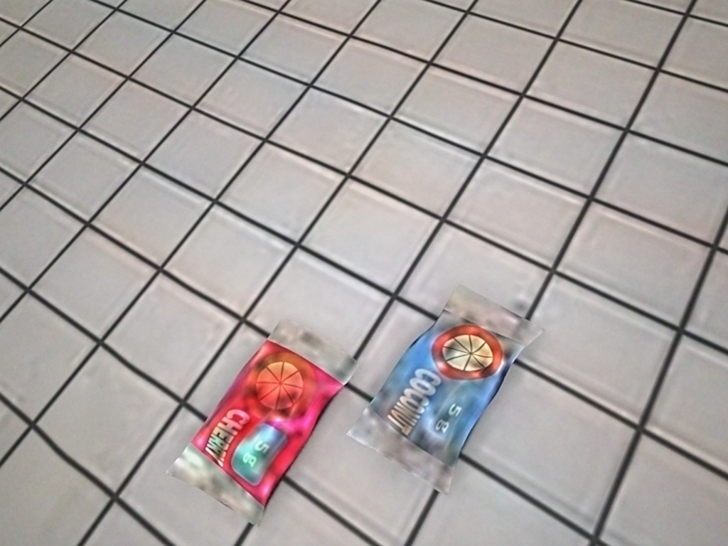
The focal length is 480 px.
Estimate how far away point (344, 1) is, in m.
0.263
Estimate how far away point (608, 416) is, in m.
0.162
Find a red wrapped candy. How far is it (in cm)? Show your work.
Position in the image: (298, 375)
Edge pixels: (213, 497), (315, 332)
Span in the image = √((315 − 213)² + (497 − 332)²) = 194 px
Physical span ≈ 6.7 cm
Depth = focal length × physical span / span in the image = 480 × 6.7 / 194 = 16.6 cm
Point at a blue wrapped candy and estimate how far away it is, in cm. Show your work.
Position in the image: (427, 397)
Edge pixels: (397, 464), (493, 301)
Span in the image = √((493 − 397)² + (464 − 301)²) = 189 px
Physical span ≈ 6.8 cm
Depth = focal length × physical span / span in the image = 480 × 6.8 / 189 = 17.3 cm
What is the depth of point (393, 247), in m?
0.198
